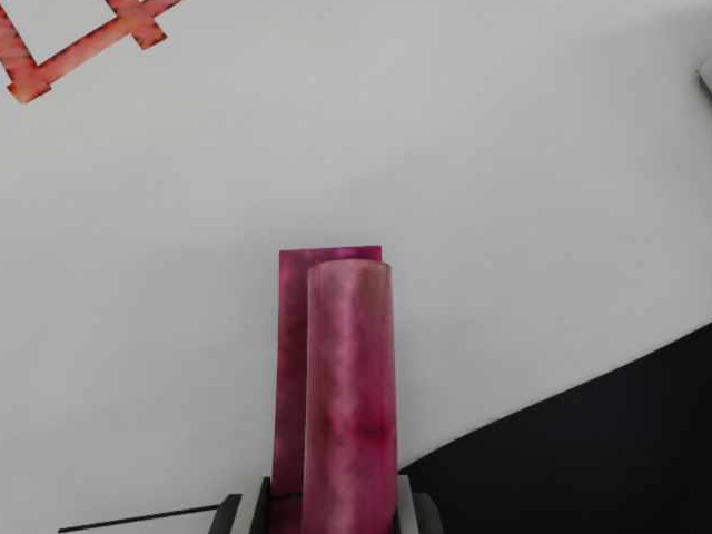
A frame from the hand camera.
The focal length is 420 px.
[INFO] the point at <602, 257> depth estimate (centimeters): 20.0
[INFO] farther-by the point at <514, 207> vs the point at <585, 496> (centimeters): 3.5
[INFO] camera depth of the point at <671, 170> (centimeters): 21.3
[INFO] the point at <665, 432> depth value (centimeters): 17.7
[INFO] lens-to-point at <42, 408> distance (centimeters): 17.8
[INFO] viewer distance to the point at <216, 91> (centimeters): 22.3
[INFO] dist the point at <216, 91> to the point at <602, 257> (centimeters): 21.4
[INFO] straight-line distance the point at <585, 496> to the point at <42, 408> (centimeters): 22.3
